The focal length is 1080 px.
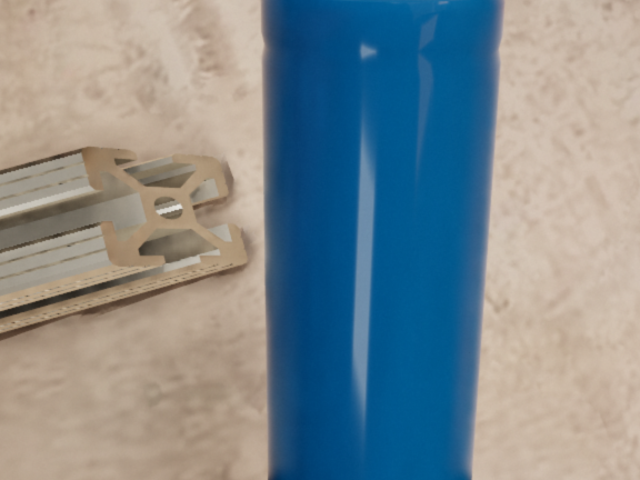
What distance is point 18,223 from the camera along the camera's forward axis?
0.22 m

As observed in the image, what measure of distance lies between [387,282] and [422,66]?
0.053 ft

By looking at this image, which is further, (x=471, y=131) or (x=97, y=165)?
(x=97, y=165)

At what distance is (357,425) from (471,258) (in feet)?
0.05

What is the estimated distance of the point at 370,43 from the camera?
75mm

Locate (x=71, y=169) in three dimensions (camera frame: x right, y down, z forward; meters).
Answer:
(-0.048, -0.014, 0.211)

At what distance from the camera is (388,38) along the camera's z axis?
0.07 m

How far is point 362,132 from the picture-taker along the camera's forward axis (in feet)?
0.25

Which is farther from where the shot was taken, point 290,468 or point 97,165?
point 97,165

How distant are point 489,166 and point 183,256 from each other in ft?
0.49

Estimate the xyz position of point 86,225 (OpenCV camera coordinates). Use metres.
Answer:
(-0.046, -0.003, 0.216)

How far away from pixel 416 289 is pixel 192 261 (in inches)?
5.69

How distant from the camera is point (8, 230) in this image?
216 millimetres

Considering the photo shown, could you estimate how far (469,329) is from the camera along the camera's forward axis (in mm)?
86

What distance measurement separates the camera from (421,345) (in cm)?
8.3

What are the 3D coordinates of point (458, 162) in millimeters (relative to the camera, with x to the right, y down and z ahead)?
(10, -6, 80)

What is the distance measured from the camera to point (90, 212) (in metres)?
0.22

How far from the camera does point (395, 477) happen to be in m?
0.09
